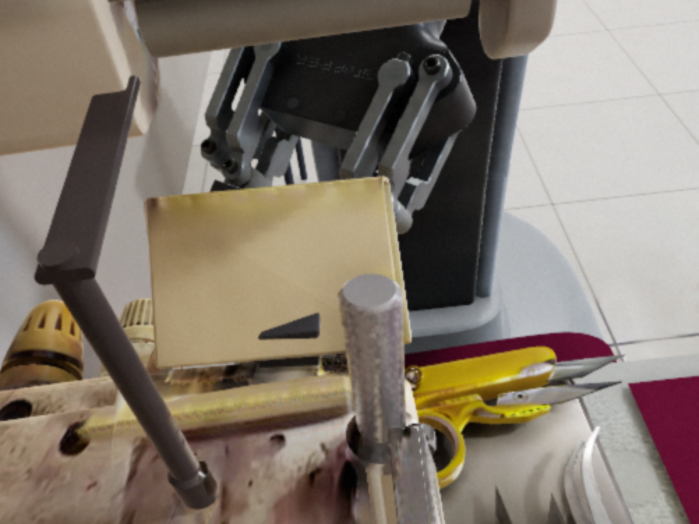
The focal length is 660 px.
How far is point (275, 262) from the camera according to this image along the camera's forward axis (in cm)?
14.2

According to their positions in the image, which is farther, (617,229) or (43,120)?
(617,229)

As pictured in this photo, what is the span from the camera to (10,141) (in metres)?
0.110

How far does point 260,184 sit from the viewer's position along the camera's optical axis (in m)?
0.246

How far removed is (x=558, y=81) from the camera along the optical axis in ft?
6.337

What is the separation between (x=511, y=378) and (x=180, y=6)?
17.6 cm

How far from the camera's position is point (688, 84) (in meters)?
1.855

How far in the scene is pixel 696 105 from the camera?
1.774 metres

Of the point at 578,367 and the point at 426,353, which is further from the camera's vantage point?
the point at 426,353

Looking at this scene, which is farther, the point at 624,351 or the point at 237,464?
the point at 624,351

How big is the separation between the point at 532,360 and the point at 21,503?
0.173 metres

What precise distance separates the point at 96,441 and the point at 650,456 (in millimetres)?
274

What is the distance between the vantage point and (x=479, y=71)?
1.886ft

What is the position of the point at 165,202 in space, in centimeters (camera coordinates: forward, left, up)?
(14.3, 4.0, 1.3)

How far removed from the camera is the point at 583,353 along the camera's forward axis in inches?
21.83

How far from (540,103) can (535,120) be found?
3.56 inches

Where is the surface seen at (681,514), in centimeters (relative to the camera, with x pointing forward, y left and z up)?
(29.3, -15.0, -11.5)
